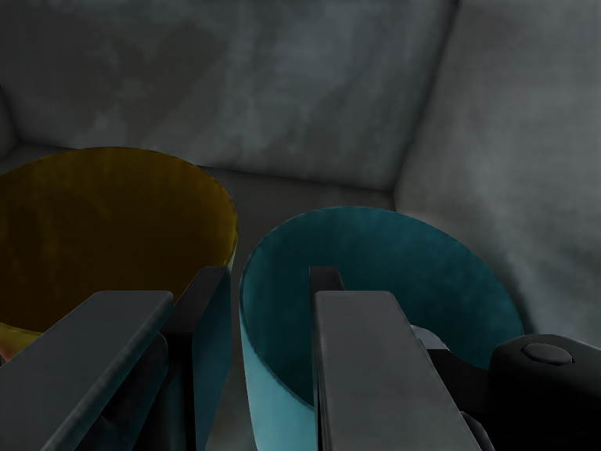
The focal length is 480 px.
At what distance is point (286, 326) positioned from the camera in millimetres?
182

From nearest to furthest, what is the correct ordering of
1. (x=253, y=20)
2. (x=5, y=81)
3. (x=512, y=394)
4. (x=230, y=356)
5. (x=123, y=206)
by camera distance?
(x=512, y=394) → (x=230, y=356) → (x=123, y=206) → (x=253, y=20) → (x=5, y=81)

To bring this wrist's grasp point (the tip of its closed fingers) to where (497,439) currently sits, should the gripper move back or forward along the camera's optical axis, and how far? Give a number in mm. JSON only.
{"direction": "back", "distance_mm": 56}

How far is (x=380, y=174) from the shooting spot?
302 millimetres

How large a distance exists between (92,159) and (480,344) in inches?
5.58

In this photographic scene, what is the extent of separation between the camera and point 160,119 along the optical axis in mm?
283

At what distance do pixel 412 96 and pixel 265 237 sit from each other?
0.16 meters

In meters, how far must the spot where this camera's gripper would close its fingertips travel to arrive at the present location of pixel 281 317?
0.07

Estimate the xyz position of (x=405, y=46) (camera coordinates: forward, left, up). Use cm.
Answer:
(24.8, -5.4, 9.2)

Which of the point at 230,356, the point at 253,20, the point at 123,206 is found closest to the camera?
the point at 230,356

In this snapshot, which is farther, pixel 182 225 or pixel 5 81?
pixel 5 81

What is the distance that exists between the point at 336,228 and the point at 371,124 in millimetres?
134

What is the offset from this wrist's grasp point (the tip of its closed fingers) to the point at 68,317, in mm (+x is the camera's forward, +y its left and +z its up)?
(-57, 17, 10)

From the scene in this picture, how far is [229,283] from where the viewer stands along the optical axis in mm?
104

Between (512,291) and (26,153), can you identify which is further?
(26,153)

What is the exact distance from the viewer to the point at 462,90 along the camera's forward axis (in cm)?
21.1

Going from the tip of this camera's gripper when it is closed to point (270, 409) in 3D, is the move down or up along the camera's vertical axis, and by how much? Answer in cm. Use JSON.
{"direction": "down", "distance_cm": 2.8}

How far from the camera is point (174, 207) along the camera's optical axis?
178mm

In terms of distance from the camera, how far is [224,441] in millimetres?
180

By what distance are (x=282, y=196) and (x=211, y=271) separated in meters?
0.20

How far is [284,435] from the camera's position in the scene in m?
0.12

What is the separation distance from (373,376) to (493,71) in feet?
0.57

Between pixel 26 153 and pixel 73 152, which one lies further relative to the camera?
pixel 26 153

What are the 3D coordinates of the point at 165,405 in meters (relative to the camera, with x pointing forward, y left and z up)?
(0.060, 0.017, -0.023)

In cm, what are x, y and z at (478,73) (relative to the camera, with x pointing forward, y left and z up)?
(19.5, -7.2, 6.2)

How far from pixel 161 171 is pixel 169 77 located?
0.12 m

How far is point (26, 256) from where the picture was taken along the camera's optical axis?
0.540ft
